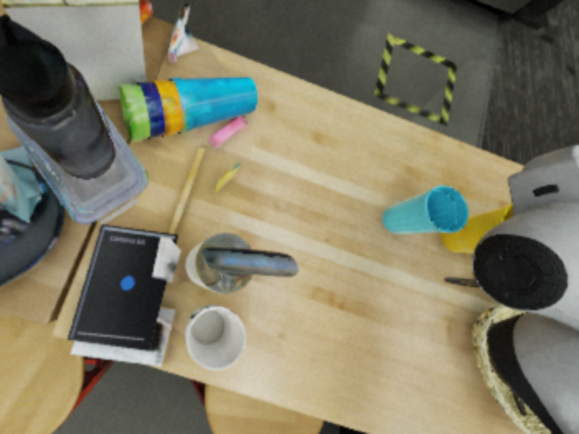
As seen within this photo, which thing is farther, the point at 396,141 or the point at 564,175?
the point at 396,141

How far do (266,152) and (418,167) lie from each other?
31.8cm

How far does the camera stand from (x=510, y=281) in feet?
1.183

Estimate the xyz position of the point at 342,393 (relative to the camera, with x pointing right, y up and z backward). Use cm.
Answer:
(7.4, -29.9, -58.0)

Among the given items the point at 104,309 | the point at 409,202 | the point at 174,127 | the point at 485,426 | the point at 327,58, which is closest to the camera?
the point at 104,309

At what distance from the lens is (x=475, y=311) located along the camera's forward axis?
71.4cm

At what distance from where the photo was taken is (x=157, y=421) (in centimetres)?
125.6

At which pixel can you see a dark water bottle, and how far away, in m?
(81,146), 0.308 m

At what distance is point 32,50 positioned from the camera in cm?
22.4

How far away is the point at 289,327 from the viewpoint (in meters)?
0.562

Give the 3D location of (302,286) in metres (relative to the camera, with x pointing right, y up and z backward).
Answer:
(0.010, -0.122, -0.584)

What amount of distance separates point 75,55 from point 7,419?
688mm

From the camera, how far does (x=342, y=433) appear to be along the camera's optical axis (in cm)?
120.1

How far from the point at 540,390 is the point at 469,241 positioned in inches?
11.79

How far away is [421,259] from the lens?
2.259ft

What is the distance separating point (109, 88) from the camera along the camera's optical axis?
464 millimetres

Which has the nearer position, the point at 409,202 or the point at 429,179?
the point at 409,202

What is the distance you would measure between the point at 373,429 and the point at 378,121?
22.43 inches
